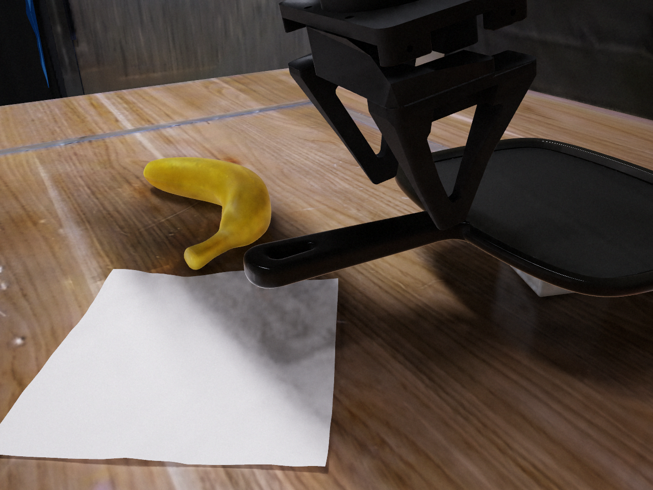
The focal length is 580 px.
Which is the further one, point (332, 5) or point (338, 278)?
point (338, 278)

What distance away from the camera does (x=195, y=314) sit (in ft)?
1.103

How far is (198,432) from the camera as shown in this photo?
10.05 inches

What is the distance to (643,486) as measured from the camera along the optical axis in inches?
8.97

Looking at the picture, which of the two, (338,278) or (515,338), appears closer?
(515,338)

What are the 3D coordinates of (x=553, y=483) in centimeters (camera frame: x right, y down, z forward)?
(9.0, 9.5, 23.0)

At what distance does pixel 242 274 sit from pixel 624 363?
22.1 centimetres

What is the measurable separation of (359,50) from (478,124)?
6.3 centimetres

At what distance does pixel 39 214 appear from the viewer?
0.466m

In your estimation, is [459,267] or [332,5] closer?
[332,5]

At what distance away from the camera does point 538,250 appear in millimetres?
283

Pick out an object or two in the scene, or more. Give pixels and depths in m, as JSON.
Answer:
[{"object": "white sheet", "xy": [268, 403], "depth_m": 0.270}, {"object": "yellow banana", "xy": [243, 220], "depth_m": 0.392}]

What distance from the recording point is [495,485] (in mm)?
230

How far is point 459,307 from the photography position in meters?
0.339

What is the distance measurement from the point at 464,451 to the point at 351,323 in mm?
103

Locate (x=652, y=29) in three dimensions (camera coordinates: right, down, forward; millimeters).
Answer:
(360, -238, 637)

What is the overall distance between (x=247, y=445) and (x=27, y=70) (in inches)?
73.78

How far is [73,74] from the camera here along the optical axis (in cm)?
188.0
